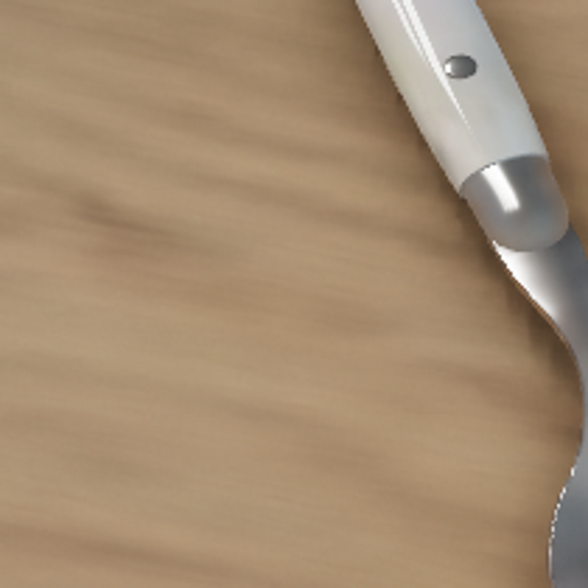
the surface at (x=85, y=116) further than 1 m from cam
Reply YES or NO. NO
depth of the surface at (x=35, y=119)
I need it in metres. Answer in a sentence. The surface at (x=35, y=119) has a depth from the camera of 0.517 m.
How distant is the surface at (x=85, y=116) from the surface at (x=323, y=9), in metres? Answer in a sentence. In the real scene, the surface at (x=323, y=9) and the surface at (x=85, y=116) are separated by 0.037 m, point to point.
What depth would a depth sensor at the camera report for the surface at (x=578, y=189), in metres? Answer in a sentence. The camera sees the surface at (x=578, y=189) at a depth of 0.507 m.
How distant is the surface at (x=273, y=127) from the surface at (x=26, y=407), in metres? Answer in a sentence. From the surface at (x=26, y=407) to the surface at (x=273, y=127) it is 0.054 m.
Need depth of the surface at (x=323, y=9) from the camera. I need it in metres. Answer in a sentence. The camera depth at the surface at (x=323, y=9) is 0.526 m.
